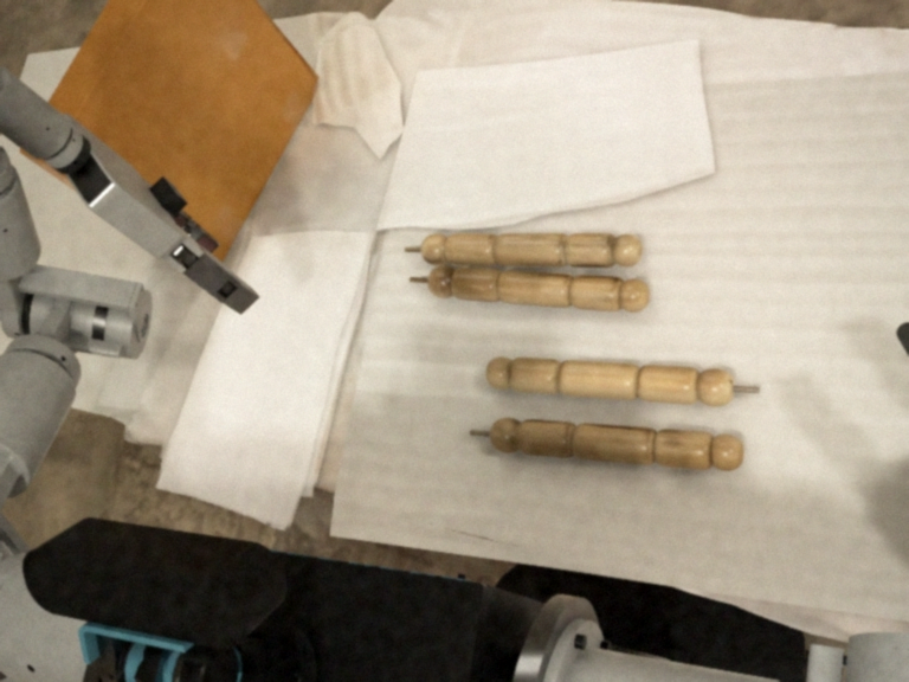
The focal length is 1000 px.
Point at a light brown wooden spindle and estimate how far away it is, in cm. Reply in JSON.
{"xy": [701, 387], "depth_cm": 122.2}
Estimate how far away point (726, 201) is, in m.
1.338
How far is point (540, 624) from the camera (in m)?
0.666
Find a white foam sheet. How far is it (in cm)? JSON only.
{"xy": [487, 137], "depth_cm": 151.4}
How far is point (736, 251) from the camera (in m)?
1.309
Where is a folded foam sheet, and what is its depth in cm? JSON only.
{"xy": [238, 413], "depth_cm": 151.5}
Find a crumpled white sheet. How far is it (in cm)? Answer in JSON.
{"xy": [356, 75], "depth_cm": 164.0}
